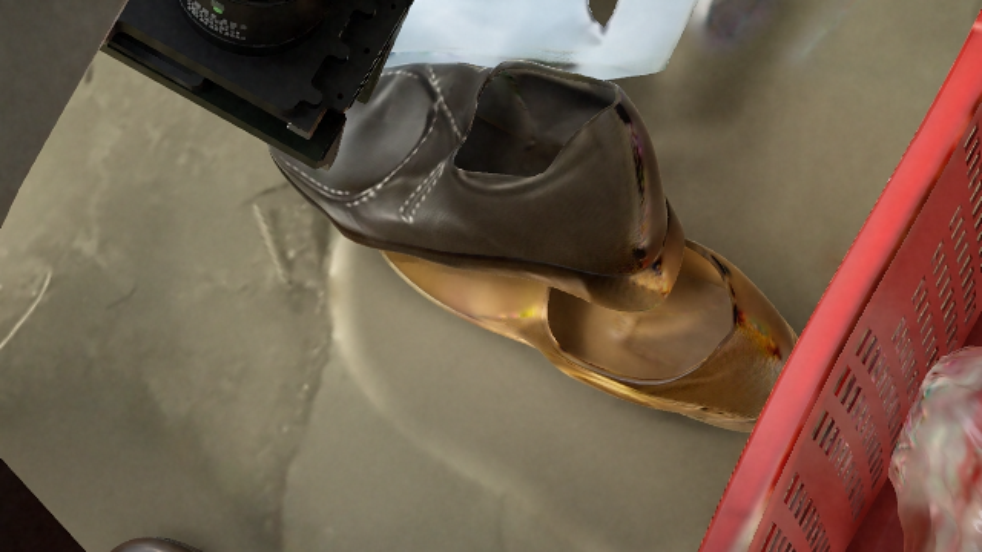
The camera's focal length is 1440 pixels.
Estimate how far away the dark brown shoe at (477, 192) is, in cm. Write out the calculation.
Physical span ≈ 11.5 cm
Opposite edges: (458, 268), (511, 60)
Apparent span = √((511 − 458)² + (268 − 60)²) = 215 px
Distance = focal length × physical span ÷ apparent span = 1440 × 11.5 ÷ 215 = 77.0 cm
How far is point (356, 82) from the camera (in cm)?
51.5
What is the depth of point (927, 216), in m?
0.56
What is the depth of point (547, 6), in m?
0.79
